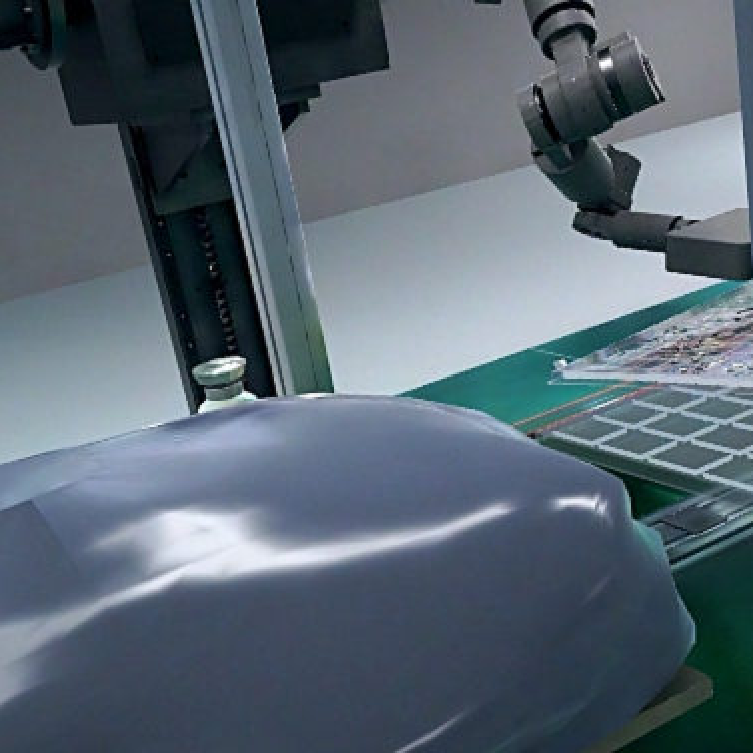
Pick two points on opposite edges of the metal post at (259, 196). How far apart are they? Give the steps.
Actual size ≈ 5.2 cm
Endpoints: (235, 202), (293, 189)
Size in the image = √((293 - 235)² + (202 - 189)²) = 59 px
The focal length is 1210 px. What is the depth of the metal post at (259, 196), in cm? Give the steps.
Distance from the camera = focal length · actual size / size in the image = 1210 · 5.2 / 59 = 106.6 cm
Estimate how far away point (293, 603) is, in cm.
47.5
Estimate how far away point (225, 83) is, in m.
0.968
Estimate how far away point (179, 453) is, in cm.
56.8
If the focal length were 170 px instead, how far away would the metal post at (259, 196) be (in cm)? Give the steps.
Distance from the camera = focal length · actual size / size in the image = 170 · 5.2 / 59 = 15.0 cm
